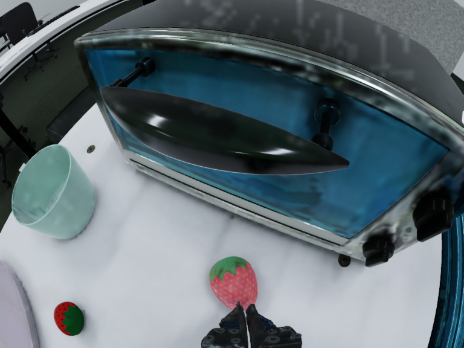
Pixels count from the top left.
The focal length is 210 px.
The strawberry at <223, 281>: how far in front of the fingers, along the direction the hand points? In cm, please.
2.3 centimetres.
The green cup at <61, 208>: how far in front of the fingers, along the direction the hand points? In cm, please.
2.0 centimetres.
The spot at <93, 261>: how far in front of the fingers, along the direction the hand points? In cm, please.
6.5 centimetres.
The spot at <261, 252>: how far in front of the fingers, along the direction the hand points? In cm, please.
7.7 centimetres.
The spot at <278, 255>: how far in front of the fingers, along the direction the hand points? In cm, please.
7.5 centimetres.
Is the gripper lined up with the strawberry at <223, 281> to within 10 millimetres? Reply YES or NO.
NO.
